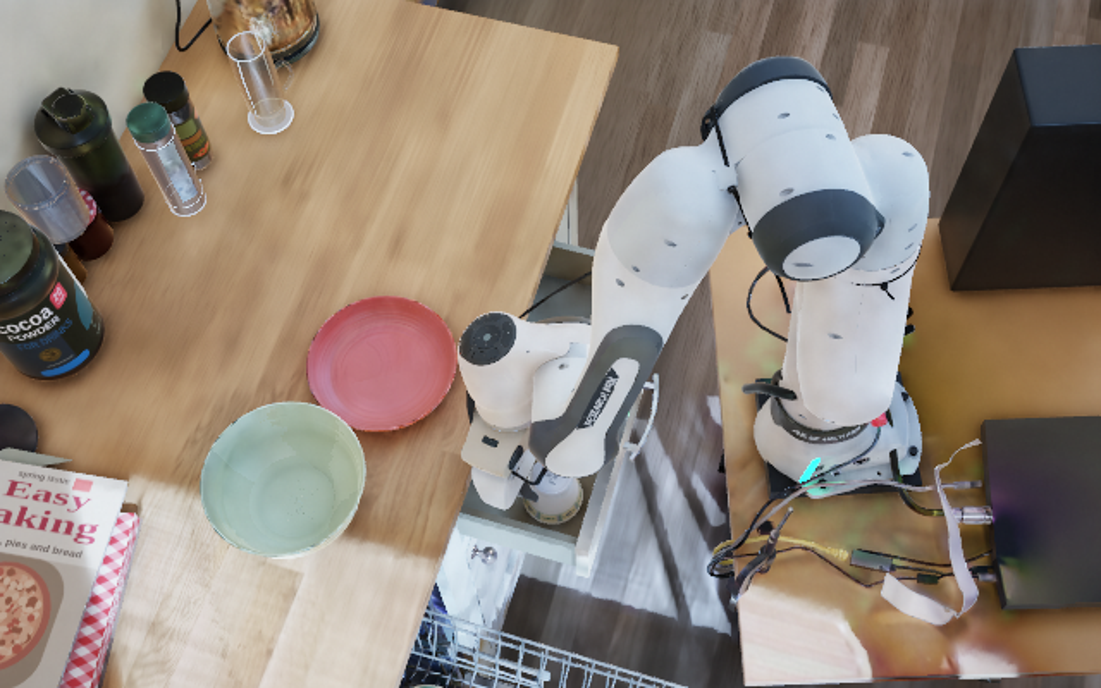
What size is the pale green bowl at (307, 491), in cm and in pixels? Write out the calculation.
Actual size: about 19.3 cm
Edges: (199, 480), (364, 480)
Apparent size = 364 - 199 = 165 px
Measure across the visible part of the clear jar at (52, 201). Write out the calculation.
Actual size: about 11.8 cm
Edges: (19, 161), (80, 235)
Apparent size = sqrt((80 - 19)^2 + (235 - 161)^2) = 96 px
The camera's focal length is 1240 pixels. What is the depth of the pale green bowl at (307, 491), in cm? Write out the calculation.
Distance = focal length * actual size / apparent size = 1240 * 19.3 / 165 = 145.0 cm
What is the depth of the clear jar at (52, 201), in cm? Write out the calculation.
Distance = focal length * actual size / apparent size = 1240 * 11.8 / 96 = 152.4 cm
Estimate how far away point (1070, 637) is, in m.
1.577
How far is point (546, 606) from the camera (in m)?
2.398
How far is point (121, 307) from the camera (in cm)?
167.9
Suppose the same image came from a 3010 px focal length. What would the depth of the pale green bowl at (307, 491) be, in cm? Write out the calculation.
Distance = focal length * actual size / apparent size = 3010 * 19.3 / 165 = 352.1 cm
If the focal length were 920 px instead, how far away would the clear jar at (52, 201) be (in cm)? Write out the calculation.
Distance = focal length * actual size / apparent size = 920 * 11.8 / 96 = 113.1 cm
